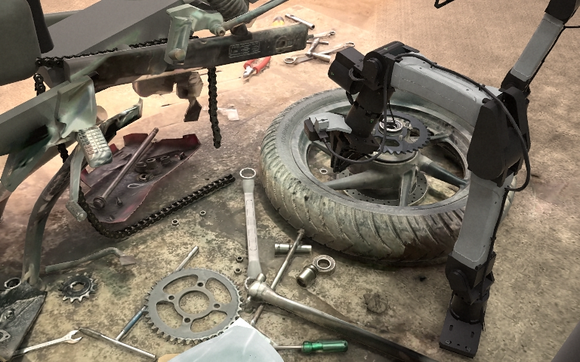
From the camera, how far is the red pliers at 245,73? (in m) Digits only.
1.96
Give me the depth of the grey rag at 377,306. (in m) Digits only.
1.21
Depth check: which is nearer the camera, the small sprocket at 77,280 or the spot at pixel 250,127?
small sprocket at 77,280
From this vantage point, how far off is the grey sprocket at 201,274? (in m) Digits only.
1.27
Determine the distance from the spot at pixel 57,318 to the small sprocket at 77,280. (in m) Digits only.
0.09
